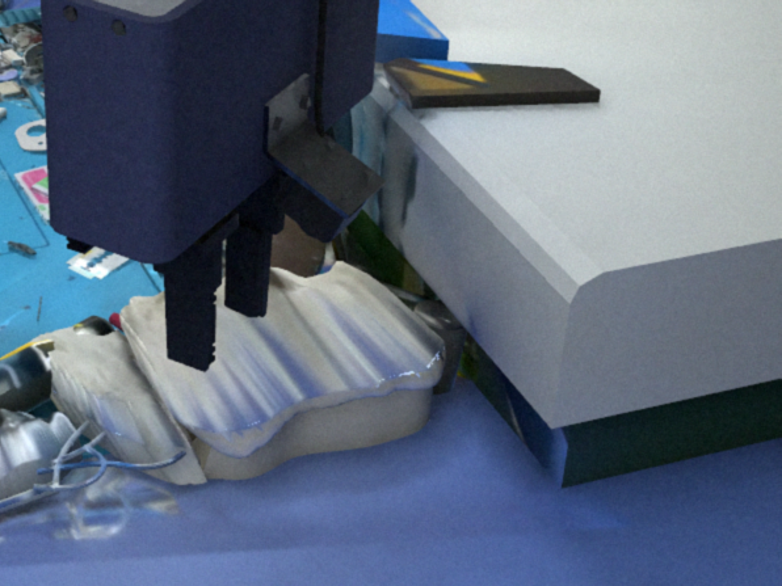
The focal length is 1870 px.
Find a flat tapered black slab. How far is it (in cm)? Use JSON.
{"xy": [462, 76], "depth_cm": 77.9}
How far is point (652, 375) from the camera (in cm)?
70.4
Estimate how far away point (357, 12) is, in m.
0.650
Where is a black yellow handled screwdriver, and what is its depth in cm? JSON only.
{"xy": [3, 386], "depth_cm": 75.3}
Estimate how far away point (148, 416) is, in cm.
74.2
